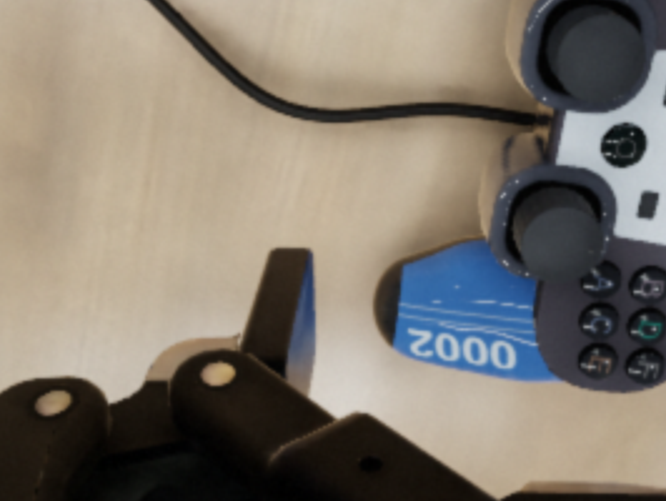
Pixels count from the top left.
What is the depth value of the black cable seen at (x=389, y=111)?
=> 24.0 centimeters
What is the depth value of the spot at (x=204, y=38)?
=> 23.9 centimeters
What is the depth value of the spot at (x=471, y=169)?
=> 25.5 centimeters
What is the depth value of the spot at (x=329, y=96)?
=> 24.9 centimeters
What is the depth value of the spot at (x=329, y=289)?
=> 27.3 centimeters
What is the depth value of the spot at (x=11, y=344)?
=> 28.5 centimeters
